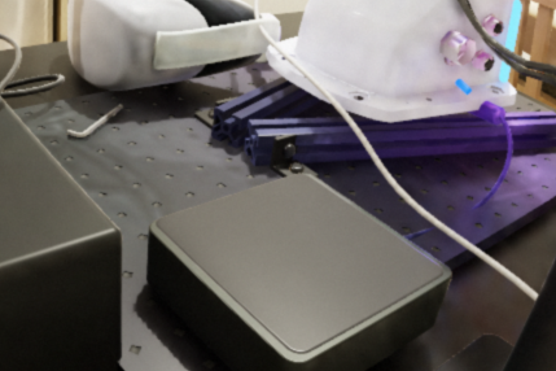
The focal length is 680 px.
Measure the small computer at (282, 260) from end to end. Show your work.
Real size ≈ 12.2 cm
Edge pixels: (220, 198), (382, 360)
Apparent size = √((382 - 220)² + (360 - 198)²) = 229 px
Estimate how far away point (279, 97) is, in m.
0.53
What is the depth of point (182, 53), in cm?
52.5
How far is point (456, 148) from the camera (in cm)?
54.4
